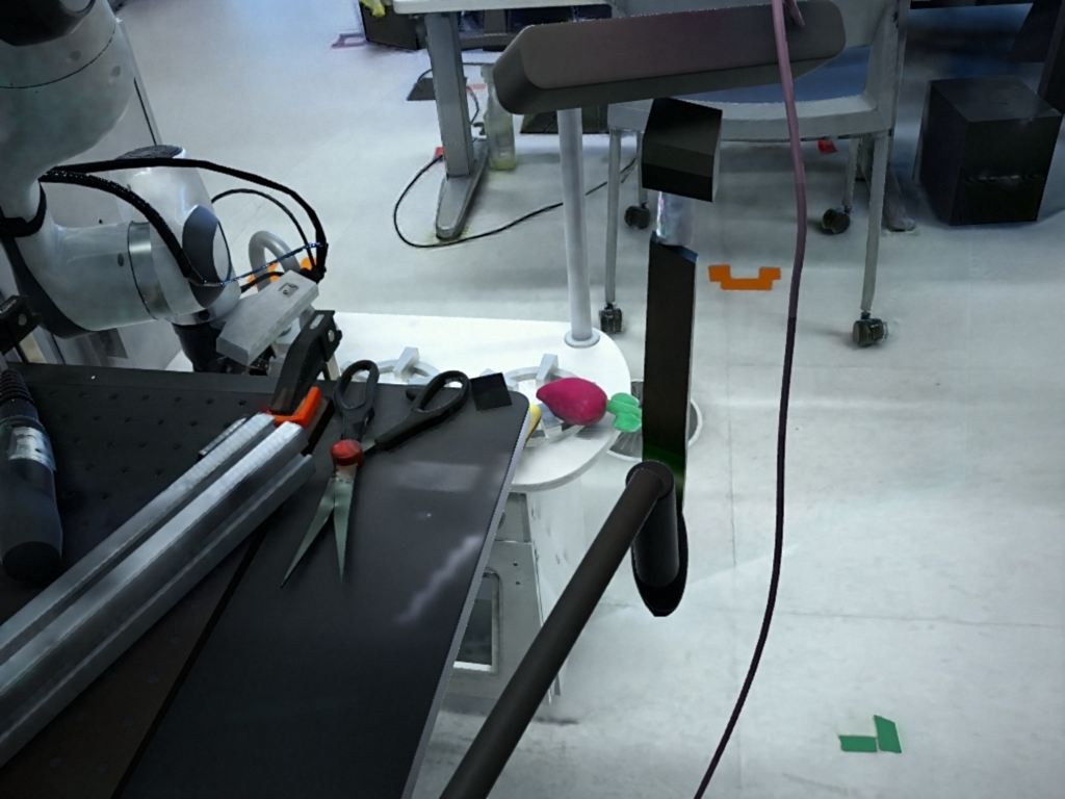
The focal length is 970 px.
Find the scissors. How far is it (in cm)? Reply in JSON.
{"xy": [341, 487], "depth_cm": 61.2}
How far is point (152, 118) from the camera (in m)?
1.156
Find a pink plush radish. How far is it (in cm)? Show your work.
Position in the image: (562, 403)
Edge pixels: (586, 425), (592, 381)
Span in the image = √((592 − 586)² + (425 − 381)²) = 44 px
Real span ≈ 4.7 cm
Distance = focal length × real span ÷ span in the image = 970 × 4.7 ÷ 44 = 103.6 cm
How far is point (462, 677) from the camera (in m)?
1.230
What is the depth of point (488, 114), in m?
2.593
